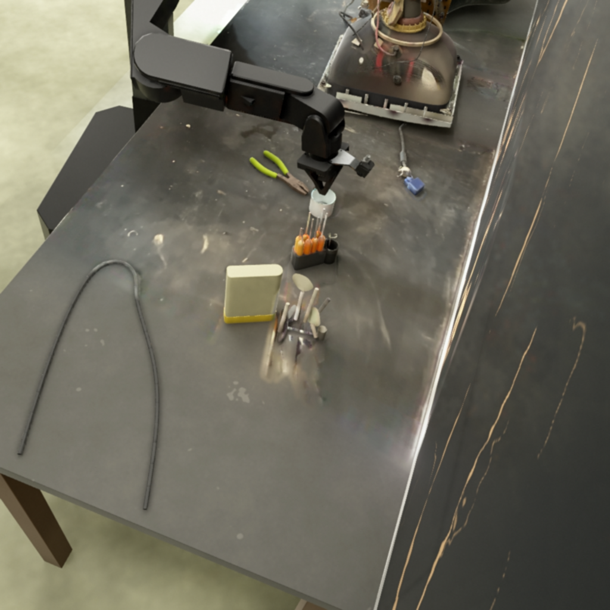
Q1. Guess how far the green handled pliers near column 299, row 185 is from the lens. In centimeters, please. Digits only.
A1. 140

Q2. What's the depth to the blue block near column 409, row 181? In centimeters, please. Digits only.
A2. 145

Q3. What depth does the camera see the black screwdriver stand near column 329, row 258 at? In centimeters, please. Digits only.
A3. 128

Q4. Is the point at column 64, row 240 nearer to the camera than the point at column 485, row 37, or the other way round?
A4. point at column 64, row 240

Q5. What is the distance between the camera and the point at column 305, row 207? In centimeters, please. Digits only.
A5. 138

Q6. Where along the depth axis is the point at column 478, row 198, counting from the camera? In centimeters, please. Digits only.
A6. 147

